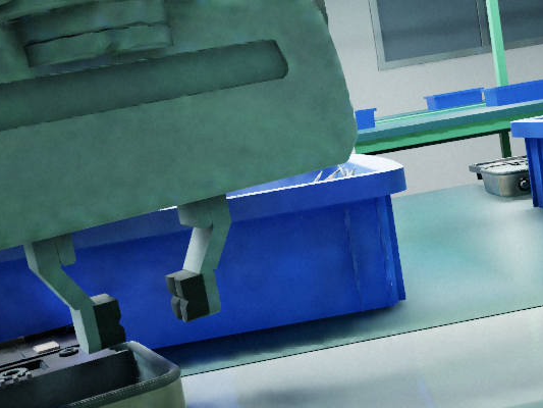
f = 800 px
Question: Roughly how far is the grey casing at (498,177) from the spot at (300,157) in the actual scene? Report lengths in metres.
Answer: As the crow flies, the grey casing at (498,177) to the spot at (300,157) is 0.418 meters.

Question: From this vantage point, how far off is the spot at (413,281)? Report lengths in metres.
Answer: The estimated depth of the spot at (413,281) from the camera is 0.456 meters.

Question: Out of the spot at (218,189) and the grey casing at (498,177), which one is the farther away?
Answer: In terms of distance to the camera, between the spot at (218,189) and the grey casing at (498,177) the larger belongs to the grey casing at (498,177).

